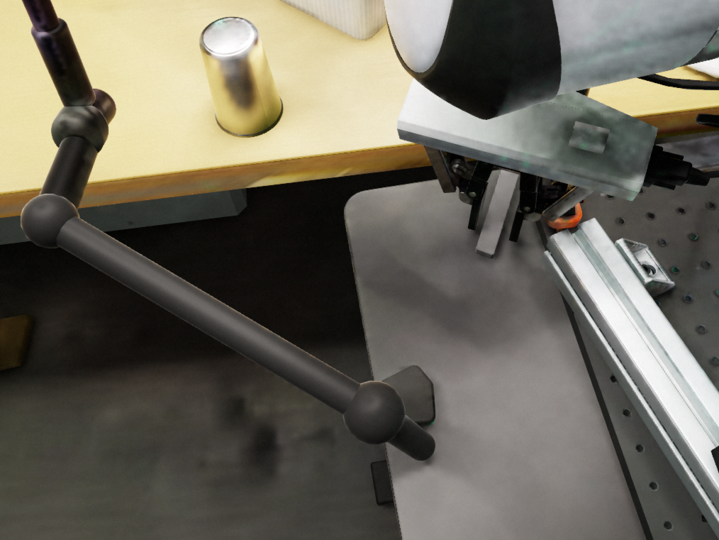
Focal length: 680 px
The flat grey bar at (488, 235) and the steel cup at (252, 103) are twenty-four centimetres apart.
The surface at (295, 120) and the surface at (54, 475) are ninety-two centimetres apart.
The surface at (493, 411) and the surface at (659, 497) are twelve centimetres apart.
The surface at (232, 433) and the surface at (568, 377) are eighty-six centimetres apart.
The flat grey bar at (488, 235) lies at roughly fifty-six centimetres from the camera.
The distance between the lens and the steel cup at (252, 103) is sixty centimetres.
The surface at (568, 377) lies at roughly fifty-one centimetres from the camera.
